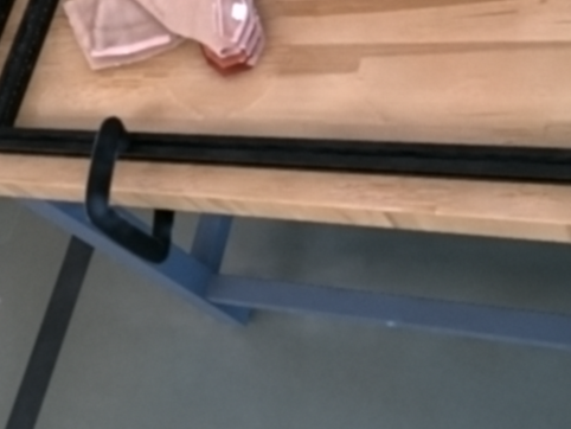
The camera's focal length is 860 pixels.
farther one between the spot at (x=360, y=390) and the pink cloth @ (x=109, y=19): the spot at (x=360, y=390)
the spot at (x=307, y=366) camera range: 1.42 meters
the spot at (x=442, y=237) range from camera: 1.41 meters
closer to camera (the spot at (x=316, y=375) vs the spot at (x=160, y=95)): the spot at (x=160, y=95)
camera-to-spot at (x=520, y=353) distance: 1.30 meters
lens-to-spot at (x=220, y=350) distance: 1.49 meters
